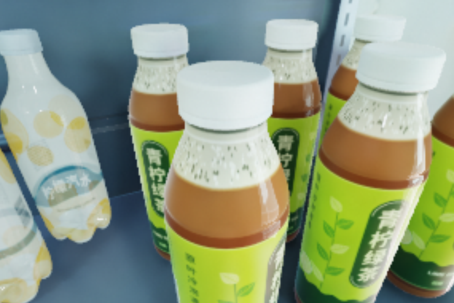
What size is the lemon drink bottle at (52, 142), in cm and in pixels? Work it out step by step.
Actual size ≈ 19.2 cm
Opposite edges: (2, 30), (93, 232)
Size in pixels = sqrt((93 - 2)^2 + (232 - 30)^2) = 222 px
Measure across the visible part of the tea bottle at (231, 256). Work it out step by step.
Actual size ≈ 5.6 cm
Opposite edges: (170, 256), (283, 256)
Size in pixels = 283 - 170 = 113 px
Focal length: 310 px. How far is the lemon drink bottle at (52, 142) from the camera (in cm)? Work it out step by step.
Depth = focal length * actual size / size in pixels = 310 * 19.2 / 222 = 26.8 cm
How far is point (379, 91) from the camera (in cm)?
15.5
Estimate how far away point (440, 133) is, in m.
0.211
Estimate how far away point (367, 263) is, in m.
0.197
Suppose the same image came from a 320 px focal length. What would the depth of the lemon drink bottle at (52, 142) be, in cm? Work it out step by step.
Depth = focal length * actual size / size in pixels = 320 * 19.2 / 222 = 27.7 cm
